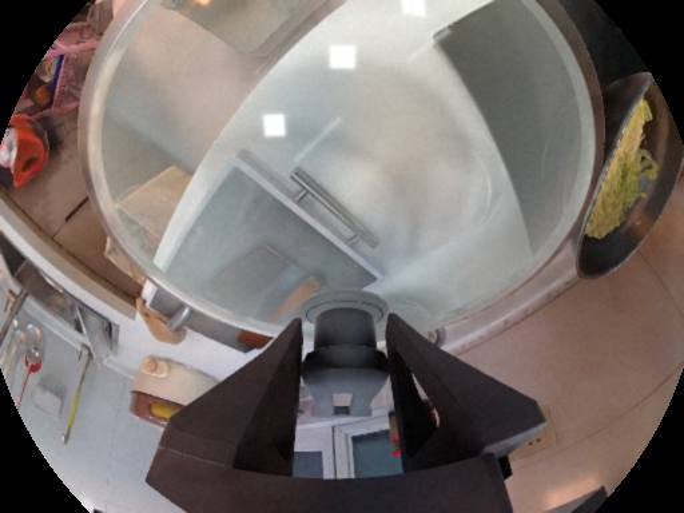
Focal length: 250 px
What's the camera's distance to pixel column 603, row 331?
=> approximately 27.3 cm
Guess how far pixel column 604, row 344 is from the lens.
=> approximately 26.1 cm
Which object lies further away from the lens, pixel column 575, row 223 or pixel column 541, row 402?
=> pixel column 541, row 402
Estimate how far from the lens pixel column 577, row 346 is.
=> approximately 30.7 cm
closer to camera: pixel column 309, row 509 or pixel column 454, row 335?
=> pixel column 309, row 509
